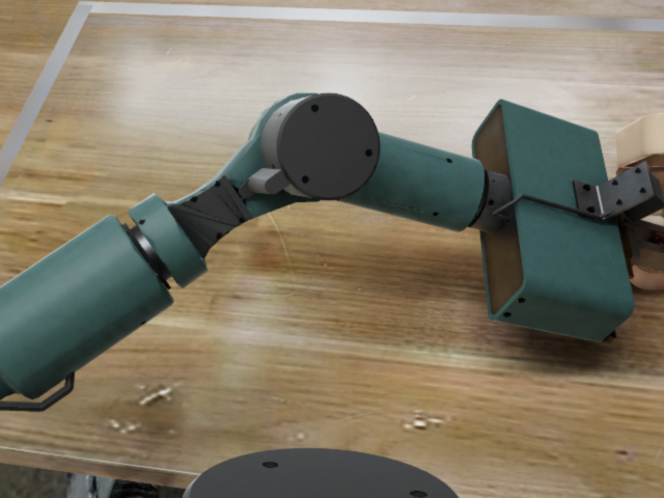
The point at column 101, row 78 or the point at column 550, row 392: which one is farther away from the camera?
Answer: The point at column 101, row 78
So how far away from us is the point at column 196, row 212 in this picture?
Answer: Approximately 494 millimeters
Would you say the point at column 23, row 134 or the point at column 144, row 451 is farther from the camera?
Answer: The point at column 23, row 134
In this picture, how far from the camera is the point at column 147, row 410?
Answer: Approximately 619 millimeters
The point at column 23, row 134 from the point at column 144, row 451, distance?
Answer: Approximately 328 millimeters
